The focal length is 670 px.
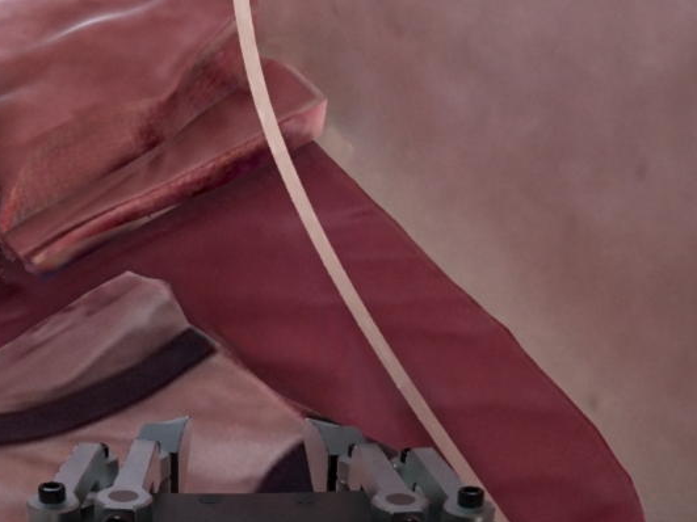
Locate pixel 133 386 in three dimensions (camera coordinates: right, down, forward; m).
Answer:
(-0.091, 0.054, 0.271)

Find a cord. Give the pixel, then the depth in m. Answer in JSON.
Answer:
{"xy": [247, 42], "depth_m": 0.247}

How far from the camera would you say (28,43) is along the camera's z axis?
34.0 centimetres

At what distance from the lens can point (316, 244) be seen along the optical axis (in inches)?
10.68

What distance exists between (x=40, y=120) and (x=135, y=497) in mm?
239

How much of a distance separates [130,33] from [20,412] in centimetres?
20.7

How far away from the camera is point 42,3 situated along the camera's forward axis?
1.196ft

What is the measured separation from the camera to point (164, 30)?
1.108 ft

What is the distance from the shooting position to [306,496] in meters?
0.136

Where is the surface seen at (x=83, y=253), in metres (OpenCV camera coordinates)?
(-0.136, -0.004, 0.324)

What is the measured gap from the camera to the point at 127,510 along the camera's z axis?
107 mm

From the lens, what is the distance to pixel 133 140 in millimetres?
327

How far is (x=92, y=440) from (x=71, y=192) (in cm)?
13.0

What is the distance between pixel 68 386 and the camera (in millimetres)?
267
